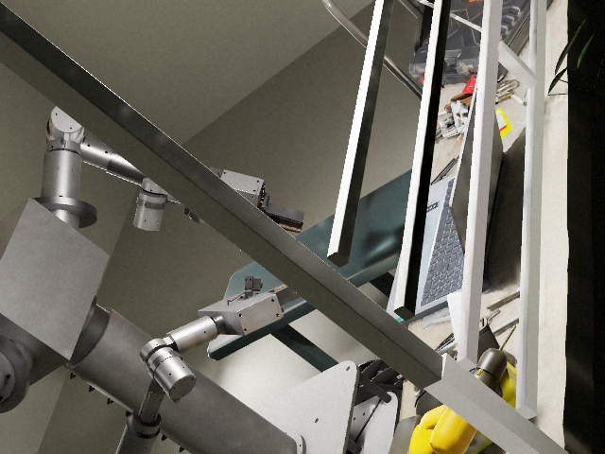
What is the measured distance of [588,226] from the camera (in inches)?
91.10

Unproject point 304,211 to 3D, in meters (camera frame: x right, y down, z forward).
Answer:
(0.008, -0.053, 4.446)

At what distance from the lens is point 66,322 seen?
260.2 cm

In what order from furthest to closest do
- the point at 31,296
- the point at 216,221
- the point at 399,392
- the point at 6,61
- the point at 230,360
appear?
the point at 230,360, the point at 399,392, the point at 31,296, the point at 216,221, the point at 6,61

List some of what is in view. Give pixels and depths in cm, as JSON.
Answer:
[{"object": "grey clamp", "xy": [459, 117], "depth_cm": 274.2}]

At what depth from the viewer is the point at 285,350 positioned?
3.940m

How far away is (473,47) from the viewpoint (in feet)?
9.104

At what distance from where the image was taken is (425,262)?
2.500m

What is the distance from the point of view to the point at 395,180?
3.335m

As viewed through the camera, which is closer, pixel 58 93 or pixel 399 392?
pixel 58 93

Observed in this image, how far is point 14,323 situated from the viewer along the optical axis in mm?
2509

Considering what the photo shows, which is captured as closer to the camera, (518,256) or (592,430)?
(592,430)

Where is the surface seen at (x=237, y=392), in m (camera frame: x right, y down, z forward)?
(-0.200, 0.509, 4.007)

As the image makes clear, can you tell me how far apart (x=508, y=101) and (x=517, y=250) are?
470mm

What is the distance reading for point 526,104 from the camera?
261.9 centimetres

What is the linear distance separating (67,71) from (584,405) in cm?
98.2

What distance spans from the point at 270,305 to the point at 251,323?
0.048 metres

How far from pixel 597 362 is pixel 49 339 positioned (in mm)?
1068
